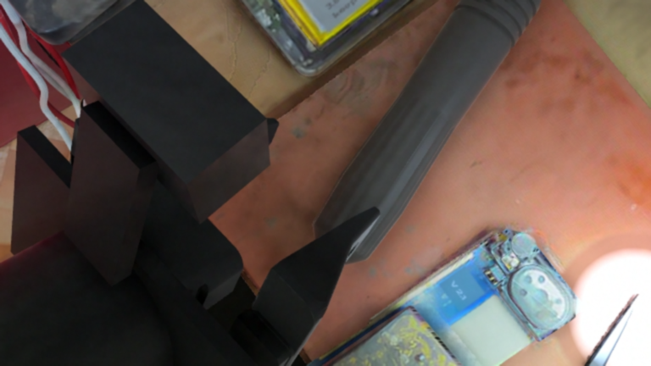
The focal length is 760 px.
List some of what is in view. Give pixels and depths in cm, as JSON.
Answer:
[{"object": "dark grey tweezers", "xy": [603, 348], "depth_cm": 34.0}]

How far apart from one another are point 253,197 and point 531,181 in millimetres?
131

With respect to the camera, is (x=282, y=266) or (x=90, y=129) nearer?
(x=90, y=129)

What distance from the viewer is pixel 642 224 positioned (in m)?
0.352

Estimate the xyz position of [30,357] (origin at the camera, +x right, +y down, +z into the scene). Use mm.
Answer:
(-74, 44, 190)

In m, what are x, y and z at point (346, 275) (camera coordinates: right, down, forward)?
(0.010, 0.043, 0.351)

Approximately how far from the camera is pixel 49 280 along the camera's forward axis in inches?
8.02

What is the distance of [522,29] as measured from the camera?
13.46 inches

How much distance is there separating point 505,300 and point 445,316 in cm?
2.8

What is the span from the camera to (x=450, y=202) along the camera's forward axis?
354 millimetres

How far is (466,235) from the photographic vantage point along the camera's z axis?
352 mm

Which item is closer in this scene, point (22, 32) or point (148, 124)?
point (148, 124)

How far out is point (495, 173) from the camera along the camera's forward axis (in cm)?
35.5

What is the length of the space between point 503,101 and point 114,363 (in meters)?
0.227

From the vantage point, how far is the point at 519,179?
1.164ft

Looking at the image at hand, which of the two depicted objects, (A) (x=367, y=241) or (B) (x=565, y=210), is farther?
(B) (x=565, y=210)

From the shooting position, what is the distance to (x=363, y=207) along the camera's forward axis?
324 millimetres

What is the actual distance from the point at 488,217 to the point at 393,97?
0.072 m
